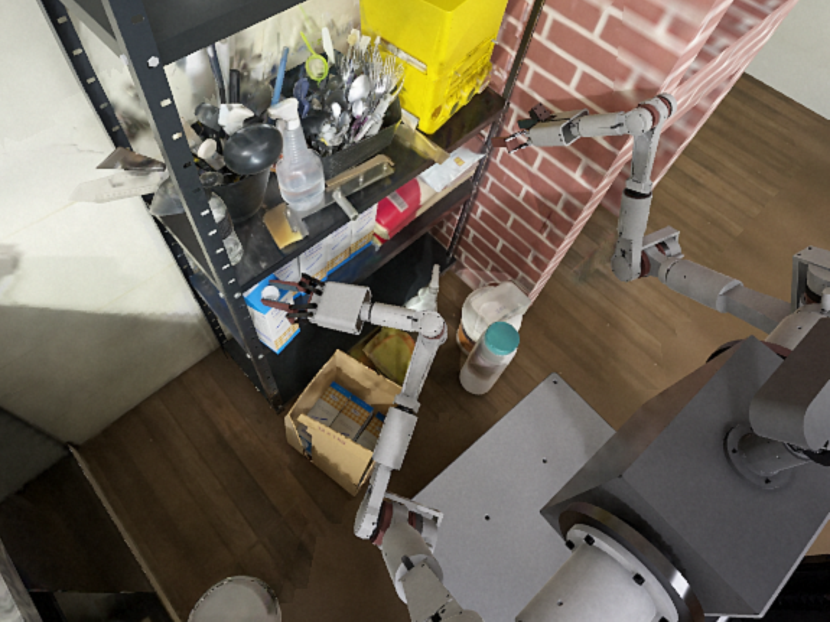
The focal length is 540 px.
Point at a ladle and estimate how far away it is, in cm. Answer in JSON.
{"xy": [261, 142], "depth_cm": 80.5}
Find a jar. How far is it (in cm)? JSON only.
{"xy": [497, 345], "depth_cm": 143.7}
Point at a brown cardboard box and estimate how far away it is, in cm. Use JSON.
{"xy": [339, 462], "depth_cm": 134.4}
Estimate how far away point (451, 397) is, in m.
1.70
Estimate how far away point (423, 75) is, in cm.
105.7
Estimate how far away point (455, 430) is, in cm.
164.3
